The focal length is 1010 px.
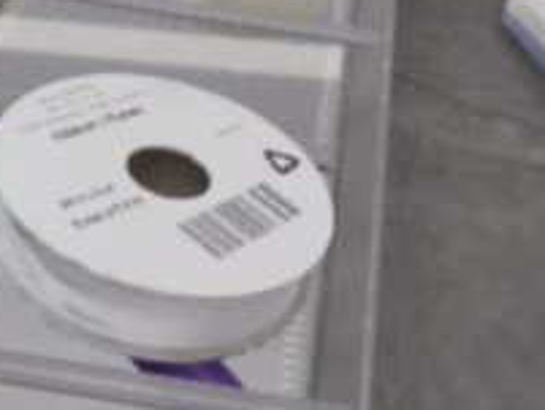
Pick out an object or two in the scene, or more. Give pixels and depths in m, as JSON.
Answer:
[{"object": "white ribbon spool", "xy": [164, 210], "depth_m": 0.226}]

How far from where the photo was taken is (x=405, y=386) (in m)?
0.245

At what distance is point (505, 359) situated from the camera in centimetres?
25.3

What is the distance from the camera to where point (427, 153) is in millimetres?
299

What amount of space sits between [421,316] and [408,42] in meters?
0.113

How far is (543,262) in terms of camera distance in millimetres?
275

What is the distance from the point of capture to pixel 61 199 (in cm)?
21.8

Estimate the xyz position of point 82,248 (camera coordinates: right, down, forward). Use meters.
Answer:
(-0.039, 0.009, 0.208)

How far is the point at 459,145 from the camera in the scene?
302 mm

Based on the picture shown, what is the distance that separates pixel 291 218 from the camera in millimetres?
238

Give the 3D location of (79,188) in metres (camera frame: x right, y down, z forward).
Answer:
(-0.042, -0.004, 0.223)

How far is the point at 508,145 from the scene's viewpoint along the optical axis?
0.300m
